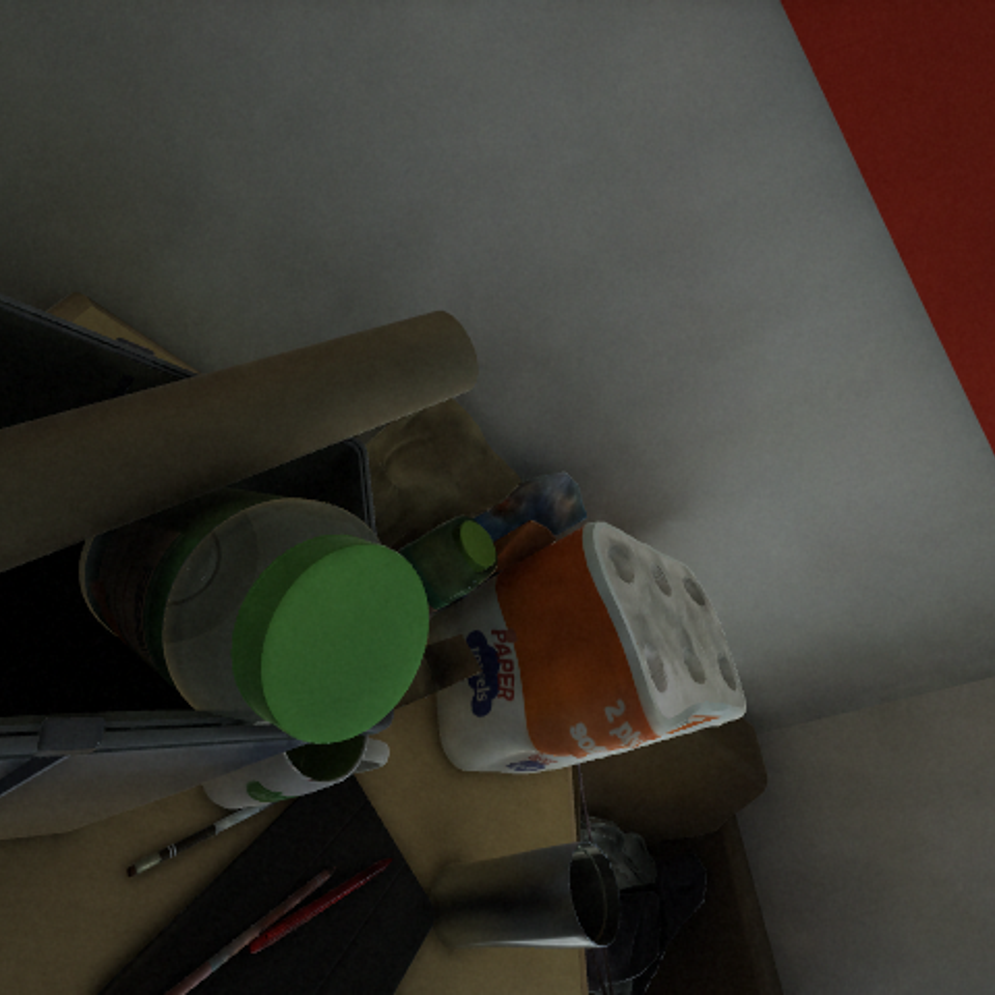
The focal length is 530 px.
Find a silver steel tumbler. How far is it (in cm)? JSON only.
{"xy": [566, 902], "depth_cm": 46.3}
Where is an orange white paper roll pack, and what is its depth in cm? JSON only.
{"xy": [579, 604], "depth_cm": 59.6}
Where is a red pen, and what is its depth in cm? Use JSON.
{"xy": [324, 900], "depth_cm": 47.6}
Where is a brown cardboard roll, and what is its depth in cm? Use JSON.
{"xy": [77, 490], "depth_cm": 17.1}
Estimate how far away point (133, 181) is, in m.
0.538
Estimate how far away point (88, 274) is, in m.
0.610
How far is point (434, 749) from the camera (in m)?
0.669
